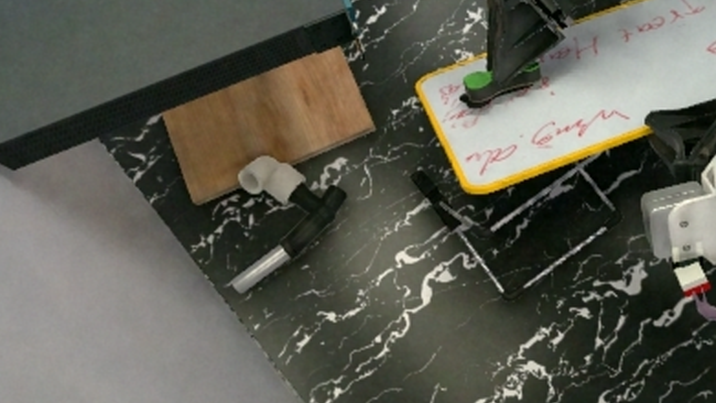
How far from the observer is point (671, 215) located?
466mm

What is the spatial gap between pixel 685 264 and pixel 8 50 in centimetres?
50.5

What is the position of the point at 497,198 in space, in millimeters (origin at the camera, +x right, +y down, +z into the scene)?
(153, -3, 805)

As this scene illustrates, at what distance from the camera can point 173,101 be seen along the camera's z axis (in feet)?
1.903

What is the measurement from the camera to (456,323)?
776mm

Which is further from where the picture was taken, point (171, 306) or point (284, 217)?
point (284, 217)

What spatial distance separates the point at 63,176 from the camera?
0.696m

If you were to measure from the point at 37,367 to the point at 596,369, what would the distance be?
537 millimetres

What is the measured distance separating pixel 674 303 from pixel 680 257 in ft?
0.954

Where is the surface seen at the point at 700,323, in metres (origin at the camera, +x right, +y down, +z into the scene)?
(0.352, 0.125, 0.732)

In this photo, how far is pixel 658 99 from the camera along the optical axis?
64.2 centimetres

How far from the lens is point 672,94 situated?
0.641 meters

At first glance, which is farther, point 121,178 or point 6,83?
point 121,178

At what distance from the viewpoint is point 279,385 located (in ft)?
2.542

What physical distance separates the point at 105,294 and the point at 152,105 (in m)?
0.144

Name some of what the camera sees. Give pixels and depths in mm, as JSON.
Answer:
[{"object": "wire easel stand", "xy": [453, 218], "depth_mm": 790}]

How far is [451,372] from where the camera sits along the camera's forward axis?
0.763m

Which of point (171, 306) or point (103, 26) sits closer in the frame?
point (103, 26)
